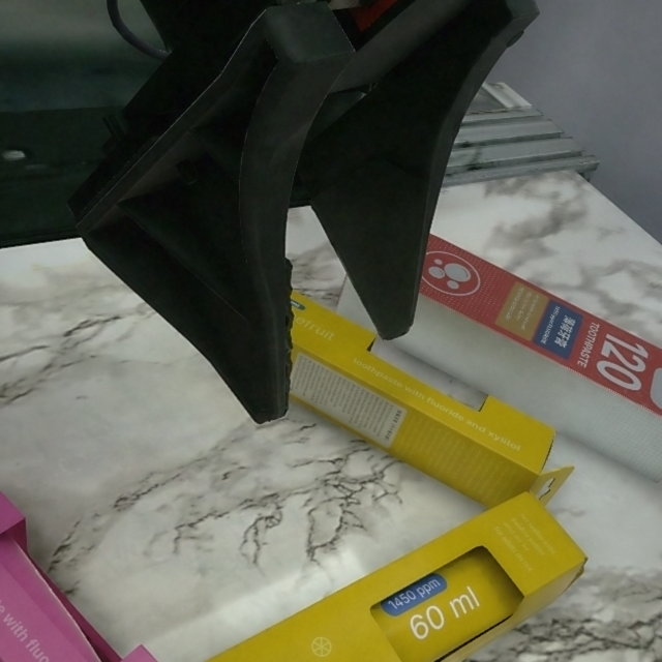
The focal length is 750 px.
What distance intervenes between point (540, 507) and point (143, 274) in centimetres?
19.8

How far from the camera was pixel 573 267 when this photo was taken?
526 millimetres

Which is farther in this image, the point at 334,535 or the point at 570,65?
the point at 570,65

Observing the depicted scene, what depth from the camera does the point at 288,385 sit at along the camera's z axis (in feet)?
0.741

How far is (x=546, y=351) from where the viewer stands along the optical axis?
385 millimetres

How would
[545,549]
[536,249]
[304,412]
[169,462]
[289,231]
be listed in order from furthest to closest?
[536,249]
[289,231]
[304,412]
[169,462]
[545,549]

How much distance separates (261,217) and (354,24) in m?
0.063

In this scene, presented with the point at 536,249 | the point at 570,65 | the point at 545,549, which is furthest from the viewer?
the point at 570,65

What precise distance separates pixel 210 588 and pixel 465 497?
13.0cm

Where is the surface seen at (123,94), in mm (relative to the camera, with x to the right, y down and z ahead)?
(-150, -171, 543)

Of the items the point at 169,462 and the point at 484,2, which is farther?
the point at 169,462

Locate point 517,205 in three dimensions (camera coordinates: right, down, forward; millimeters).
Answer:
(141, -95, 569)

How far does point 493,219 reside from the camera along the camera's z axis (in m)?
0.546

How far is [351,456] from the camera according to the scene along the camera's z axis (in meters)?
0.359

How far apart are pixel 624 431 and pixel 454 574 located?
142mm

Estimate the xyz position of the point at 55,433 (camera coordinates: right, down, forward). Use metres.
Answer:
(-0.120, 0.045, 0.328)

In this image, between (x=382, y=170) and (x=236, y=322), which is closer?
(x=236, y=322)

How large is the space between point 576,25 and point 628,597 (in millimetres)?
515

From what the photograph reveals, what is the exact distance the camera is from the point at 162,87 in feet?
0.675

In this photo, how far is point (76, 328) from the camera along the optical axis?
37.4cm

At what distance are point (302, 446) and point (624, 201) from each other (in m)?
0.440

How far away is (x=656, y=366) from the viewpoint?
39.9 cm

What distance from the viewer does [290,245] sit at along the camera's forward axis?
46.5 centimetres
